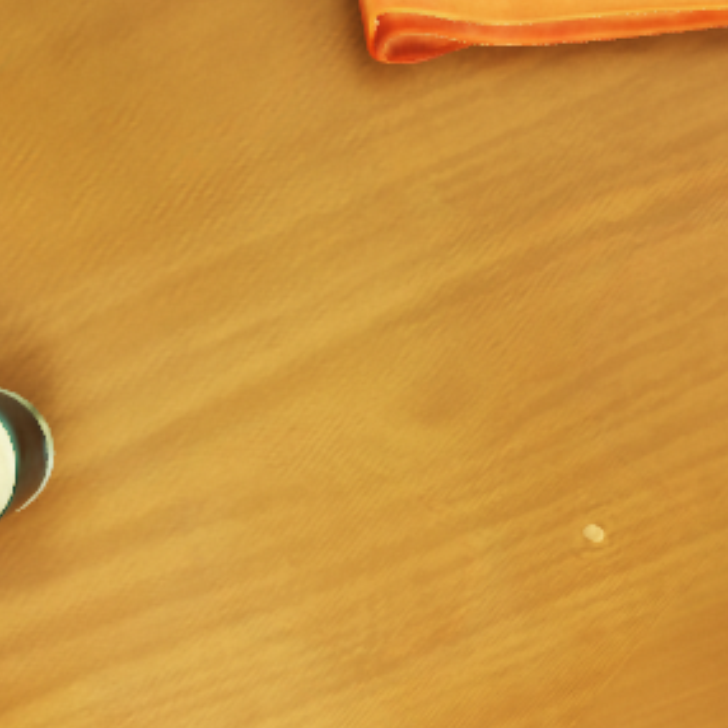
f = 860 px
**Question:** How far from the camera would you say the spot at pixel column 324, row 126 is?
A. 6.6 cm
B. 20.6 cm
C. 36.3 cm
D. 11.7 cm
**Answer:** B.

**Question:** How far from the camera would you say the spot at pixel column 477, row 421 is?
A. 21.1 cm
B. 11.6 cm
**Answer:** A.

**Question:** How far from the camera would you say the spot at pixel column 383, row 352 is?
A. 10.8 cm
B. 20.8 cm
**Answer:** B.

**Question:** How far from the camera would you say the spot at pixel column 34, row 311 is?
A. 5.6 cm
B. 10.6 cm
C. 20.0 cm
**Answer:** C.

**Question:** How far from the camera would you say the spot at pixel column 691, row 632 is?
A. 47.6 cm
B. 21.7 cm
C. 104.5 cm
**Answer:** B.

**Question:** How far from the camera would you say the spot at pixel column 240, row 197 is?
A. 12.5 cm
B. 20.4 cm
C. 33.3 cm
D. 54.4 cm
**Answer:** B.

